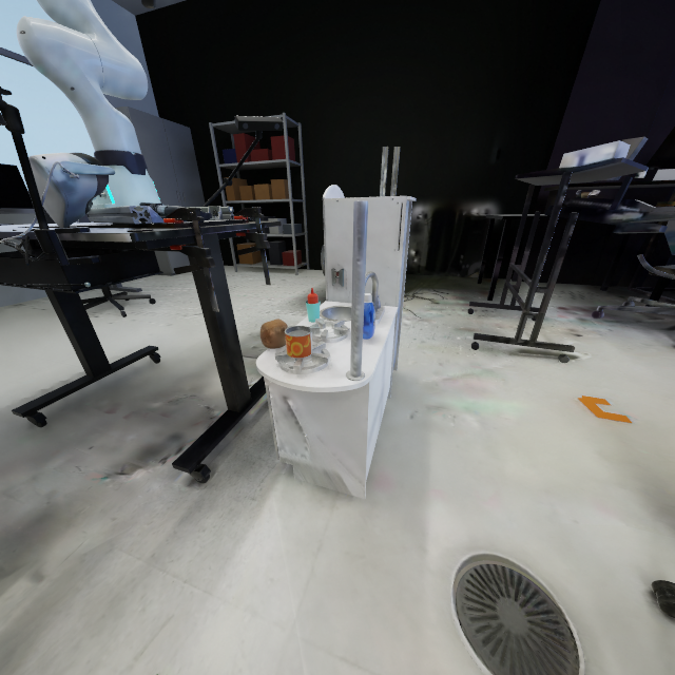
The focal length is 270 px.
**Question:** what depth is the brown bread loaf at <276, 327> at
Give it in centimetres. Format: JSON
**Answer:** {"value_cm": 71.7}

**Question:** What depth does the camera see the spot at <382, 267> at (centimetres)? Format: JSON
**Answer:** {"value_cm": 99.4}

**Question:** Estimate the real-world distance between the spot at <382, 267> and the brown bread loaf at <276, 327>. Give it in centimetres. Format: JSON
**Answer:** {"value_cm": 49.0}

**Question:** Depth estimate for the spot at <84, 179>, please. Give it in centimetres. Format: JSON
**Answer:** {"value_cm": 60.9}

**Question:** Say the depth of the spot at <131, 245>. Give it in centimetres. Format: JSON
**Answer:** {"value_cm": 87.6}

